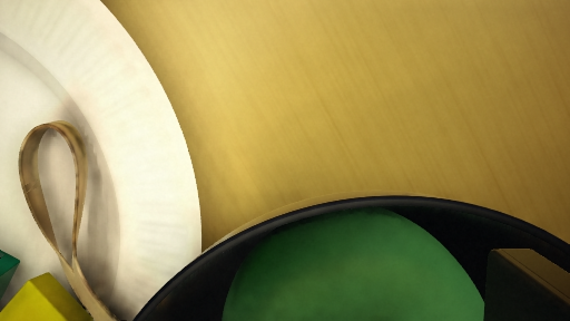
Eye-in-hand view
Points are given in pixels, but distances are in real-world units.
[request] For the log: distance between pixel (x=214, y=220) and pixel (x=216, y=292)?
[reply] 29 millimetres
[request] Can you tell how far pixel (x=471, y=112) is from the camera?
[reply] 184 millimetres
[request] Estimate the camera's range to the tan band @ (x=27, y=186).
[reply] 176 millimetres
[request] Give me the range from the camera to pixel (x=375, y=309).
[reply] 108 millimetres
